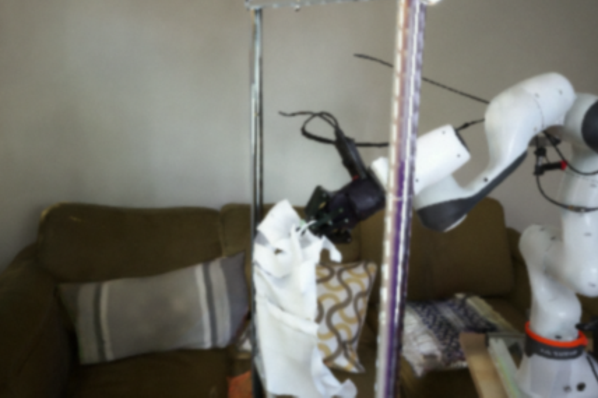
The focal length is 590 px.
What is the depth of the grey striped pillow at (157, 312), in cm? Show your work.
Actual span: about 59.7 cm
Edges: (75, 328), (248, 295)
Span in the image = sqrt((248 - 75)^2 + (328 - 295)^2) = 176 px
Distance = focal length * actual span / span in the image = 590 * 59.7 / 176 = 200.1 cm
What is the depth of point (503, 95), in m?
1.185
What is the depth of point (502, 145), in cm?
115.9
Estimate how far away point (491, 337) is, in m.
1.665
